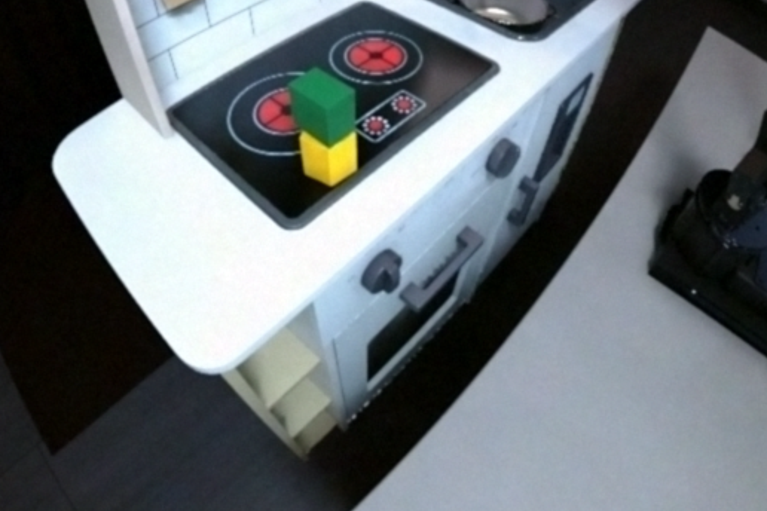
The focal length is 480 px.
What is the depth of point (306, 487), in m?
0.69
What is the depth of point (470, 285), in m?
0.81
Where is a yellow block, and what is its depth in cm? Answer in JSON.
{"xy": [332, 170], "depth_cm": 34.4}
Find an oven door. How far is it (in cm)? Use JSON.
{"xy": [427, 306], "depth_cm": 68.8}
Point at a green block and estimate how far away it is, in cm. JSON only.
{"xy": [315, 109], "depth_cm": 30.7}
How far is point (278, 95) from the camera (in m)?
0.42
